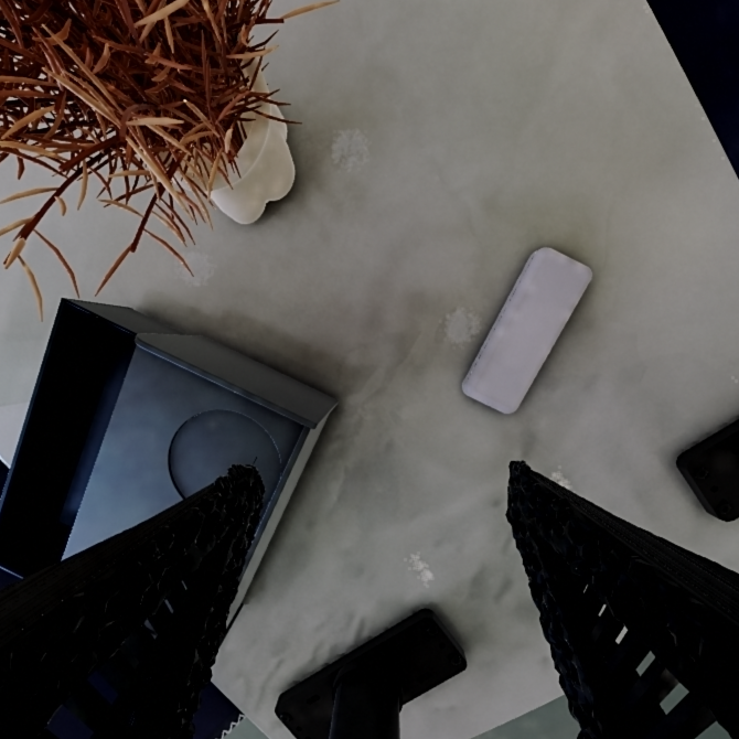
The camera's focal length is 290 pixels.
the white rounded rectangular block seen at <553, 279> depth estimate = 235 millimetres
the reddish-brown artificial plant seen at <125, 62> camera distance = 134 millimetres
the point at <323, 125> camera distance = 257 millimetres
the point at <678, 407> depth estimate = 252 millimetres
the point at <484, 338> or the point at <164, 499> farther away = the point at <484, 338>
